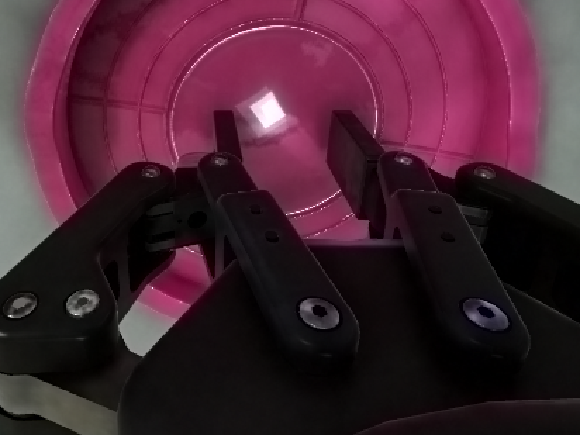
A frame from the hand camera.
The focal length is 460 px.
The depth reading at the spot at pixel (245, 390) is 7.3 cm.
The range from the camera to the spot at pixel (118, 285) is 10.3 cm.
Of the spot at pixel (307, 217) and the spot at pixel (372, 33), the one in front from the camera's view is the spot at pixel (372, 33).
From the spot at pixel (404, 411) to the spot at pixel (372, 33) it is 12.5 cm.
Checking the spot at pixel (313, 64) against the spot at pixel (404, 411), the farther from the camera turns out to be the spot at pixel (313, 64).
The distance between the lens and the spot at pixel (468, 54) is 17.0 cm.
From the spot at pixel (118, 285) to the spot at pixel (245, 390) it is 4.4 cm.
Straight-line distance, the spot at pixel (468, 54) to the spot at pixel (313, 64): 5.5 cm.
